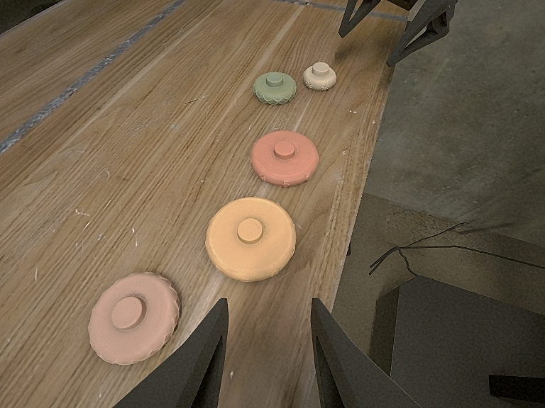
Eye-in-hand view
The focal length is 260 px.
gripper advance to level with the point at (314,288)	104 millimetres
the point at (314,288) L/R of the gripper	right
the point at (60,299) offset left or right of the gripper	left 201 millimetres
L/R offset from the jaws to the point at (208,79)	left 105 millimetres
Cam view up-or-down from the tool axis for the point at (208,79)	up
